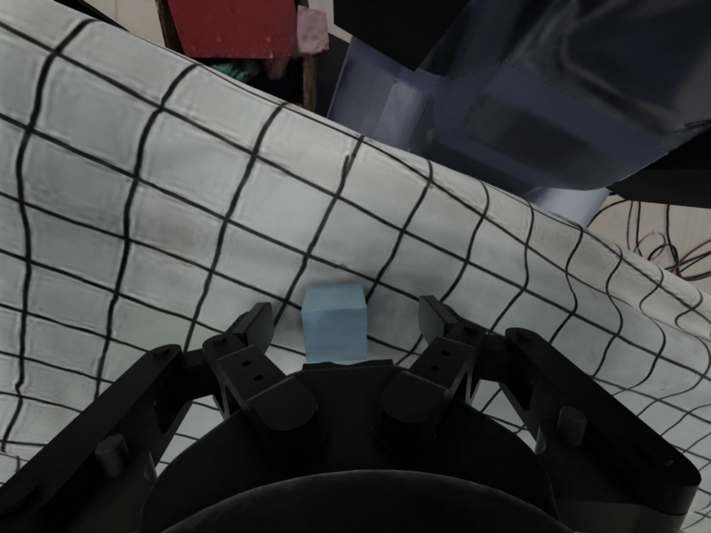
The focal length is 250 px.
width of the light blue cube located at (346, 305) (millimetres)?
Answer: around 35 millimetres
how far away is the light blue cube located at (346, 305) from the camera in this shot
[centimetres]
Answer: around 13.6 centimetres
